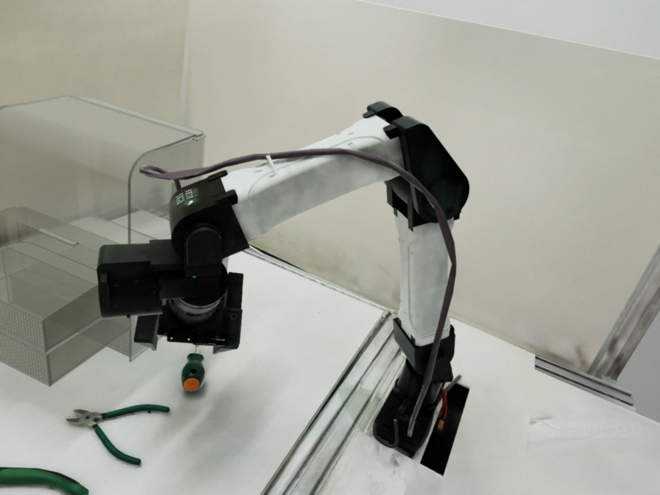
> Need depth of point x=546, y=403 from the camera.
It's about 0.805m away.
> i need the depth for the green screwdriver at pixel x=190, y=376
0.663m or so.
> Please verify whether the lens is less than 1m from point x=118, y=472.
yes
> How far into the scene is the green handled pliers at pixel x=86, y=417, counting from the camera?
Depth: 0.600m.
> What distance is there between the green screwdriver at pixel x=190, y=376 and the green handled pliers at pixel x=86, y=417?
That's roughly 0.137m.
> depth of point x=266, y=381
The depth is 0.728m.
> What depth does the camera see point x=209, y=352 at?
Somewhere near 0.761m.
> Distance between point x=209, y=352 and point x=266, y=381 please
About 0.110m.
